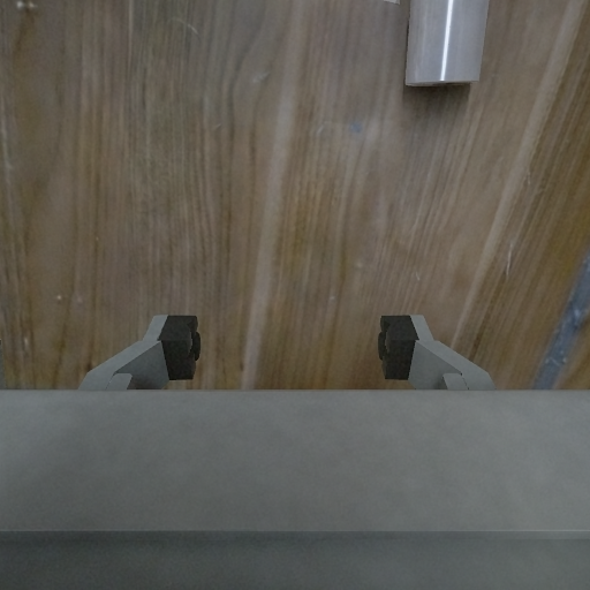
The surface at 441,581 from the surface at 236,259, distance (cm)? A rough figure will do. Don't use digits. twenty-nine centimetres
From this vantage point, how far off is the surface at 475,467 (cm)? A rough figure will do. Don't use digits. nine centimetres
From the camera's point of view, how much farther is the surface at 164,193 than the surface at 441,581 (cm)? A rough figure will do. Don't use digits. twenty-five centimetres
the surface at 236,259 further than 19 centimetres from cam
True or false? true
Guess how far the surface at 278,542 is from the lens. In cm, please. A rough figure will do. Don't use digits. eight centimetres
